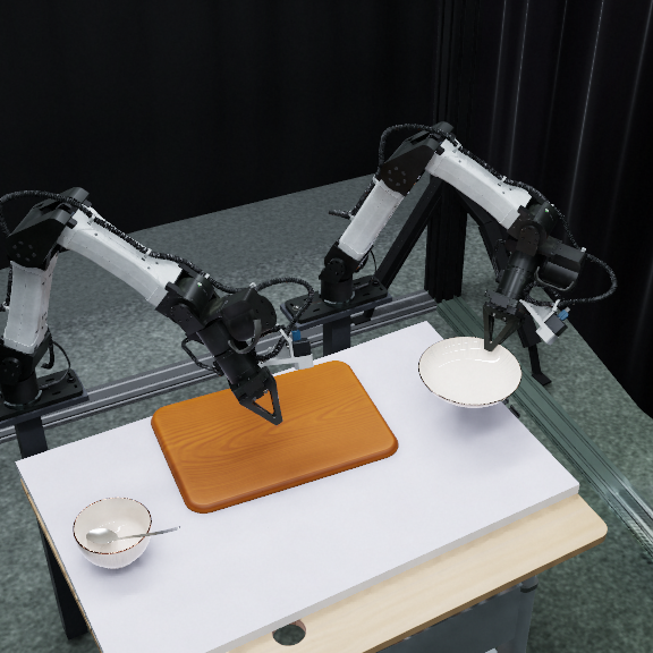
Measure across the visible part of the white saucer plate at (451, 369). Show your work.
Real size ≈ 17.9 cm
Edges: (418, 372), (521, 372)
Apparent size = 521 - 418 = 103 px
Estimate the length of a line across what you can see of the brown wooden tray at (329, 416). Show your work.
Real size ≈ 37.3 cm
Edges: (167, 465), (373, 402)
Apparent size = √((373 - 167)² + (465 - 402)²) = 215 px
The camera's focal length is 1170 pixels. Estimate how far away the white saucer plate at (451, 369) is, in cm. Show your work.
Distance from the camera = focal length × real size / apparent size = 1170 × 17.9 / 103 = 203.3 cm
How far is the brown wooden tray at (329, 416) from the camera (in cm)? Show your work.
Distance from the camera = focal length × real size / apparent size = 1170 × 37.3 / 215 = 203.0 cm
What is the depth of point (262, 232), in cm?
364.2
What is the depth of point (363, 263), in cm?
233.4
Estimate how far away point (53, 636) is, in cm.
246.0
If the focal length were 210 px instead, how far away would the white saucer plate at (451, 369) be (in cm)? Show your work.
Distance from the camera = focal length × real size / apparent size = 210 × 17.9 / 103 = 36.5 cm
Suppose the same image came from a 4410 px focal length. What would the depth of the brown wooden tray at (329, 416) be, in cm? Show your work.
Distance from the camera = focal length × real size / apparent size = 4410 × 37.3 / 215 = 765.1 cm
